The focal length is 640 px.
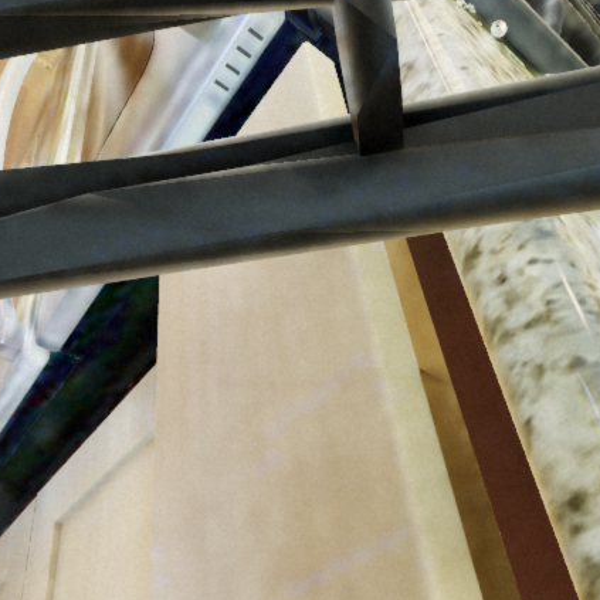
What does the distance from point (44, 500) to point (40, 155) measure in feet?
1.713

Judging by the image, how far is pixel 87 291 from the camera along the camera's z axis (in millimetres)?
463

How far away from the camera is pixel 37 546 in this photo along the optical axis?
0.492 meters

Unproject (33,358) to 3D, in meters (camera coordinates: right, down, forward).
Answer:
(-0.223, 0.048, 0.505)

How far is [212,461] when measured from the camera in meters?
0.231

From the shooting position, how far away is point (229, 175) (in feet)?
0.107

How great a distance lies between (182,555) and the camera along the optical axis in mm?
217

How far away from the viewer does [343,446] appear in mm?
180

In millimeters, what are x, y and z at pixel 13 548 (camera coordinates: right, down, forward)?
(-278, 238, 547)

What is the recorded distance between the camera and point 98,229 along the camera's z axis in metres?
0.033

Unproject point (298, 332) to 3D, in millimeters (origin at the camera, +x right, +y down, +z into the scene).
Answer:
(-2, 13, 225)

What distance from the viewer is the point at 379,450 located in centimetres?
16.9

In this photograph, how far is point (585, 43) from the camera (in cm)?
48.7
